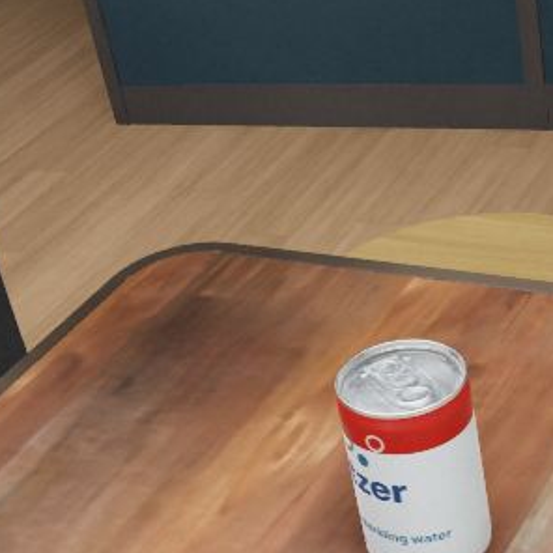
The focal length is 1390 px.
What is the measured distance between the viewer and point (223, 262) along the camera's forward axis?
0.853m

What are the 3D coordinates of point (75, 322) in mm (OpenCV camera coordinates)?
(-120, 27, 822)

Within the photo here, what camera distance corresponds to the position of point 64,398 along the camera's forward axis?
0.753 metres

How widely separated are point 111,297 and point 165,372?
10.1 centimetres

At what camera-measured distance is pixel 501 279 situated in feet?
2.534

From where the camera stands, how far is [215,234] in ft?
8.018

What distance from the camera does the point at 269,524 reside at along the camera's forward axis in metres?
0.630

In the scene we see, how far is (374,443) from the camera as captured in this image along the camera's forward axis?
21.42 inches

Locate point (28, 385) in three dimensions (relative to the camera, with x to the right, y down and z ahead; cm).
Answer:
(-13.9, 6.1, 77.2)

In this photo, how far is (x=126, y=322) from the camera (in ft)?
2.666

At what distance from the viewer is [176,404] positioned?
728 millimetres

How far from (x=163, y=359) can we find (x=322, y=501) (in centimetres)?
16.6

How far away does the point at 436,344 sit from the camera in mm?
571

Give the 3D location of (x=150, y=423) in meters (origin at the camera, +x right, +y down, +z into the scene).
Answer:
(-0.065, 0.076, 0.718)
